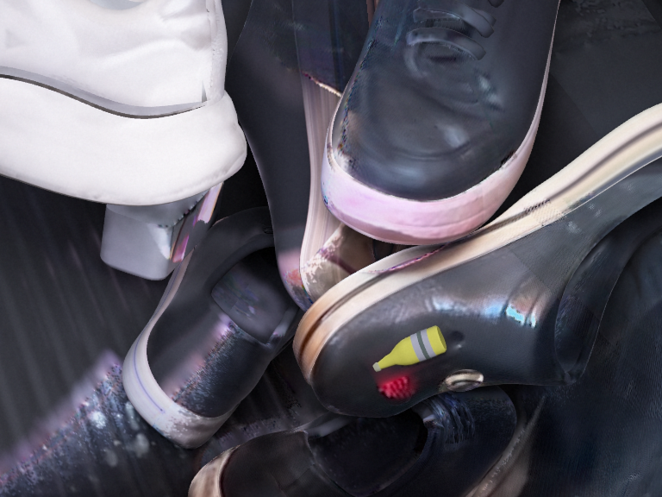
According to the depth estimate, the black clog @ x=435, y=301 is 79.9 cm from the camera.
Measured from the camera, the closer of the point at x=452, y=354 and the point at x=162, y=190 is the point at x=162, y=190.
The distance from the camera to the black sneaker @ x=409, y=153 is 77.5 cm.
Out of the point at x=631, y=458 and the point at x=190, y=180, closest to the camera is the point at x=190, y=180.
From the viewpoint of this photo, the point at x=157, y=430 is 85.8 cm away.
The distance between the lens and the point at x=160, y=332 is 85.6 cm.
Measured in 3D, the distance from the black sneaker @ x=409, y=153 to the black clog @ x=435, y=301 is 7.5 cm.
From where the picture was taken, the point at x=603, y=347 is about 86.9 cm away.
